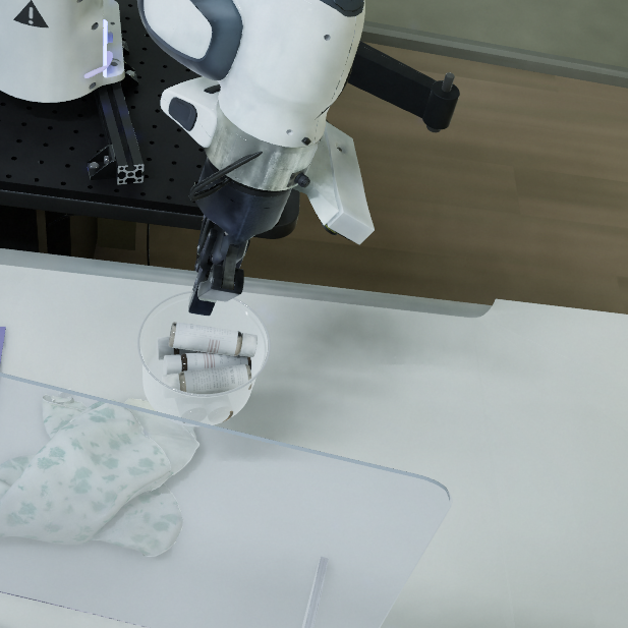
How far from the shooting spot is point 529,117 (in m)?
2.642

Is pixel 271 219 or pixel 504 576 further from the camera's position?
pixel 504 576

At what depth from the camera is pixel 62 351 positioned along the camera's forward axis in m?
1.106

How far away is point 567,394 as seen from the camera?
46.06 inches

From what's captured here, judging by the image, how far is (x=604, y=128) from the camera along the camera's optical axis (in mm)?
2665

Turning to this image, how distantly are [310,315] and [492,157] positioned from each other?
1460mm

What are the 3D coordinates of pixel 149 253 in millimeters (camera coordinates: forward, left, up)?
(2149, 337, 125)

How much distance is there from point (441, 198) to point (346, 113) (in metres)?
0.345

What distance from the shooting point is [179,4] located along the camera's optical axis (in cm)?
76.6

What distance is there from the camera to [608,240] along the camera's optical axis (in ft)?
7.857

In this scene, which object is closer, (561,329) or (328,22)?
(328,22)

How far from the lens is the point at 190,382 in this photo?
92.4 centimetres

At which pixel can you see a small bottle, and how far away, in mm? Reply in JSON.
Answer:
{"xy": [220, 344], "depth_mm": 940}

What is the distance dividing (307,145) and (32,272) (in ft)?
1.604

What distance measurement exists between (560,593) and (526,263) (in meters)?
1.375

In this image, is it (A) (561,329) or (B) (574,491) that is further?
(A) (561,329)

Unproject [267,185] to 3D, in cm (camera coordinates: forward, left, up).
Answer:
(82.4, 3.7, 10.3)

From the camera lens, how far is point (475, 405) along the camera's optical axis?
1.141m
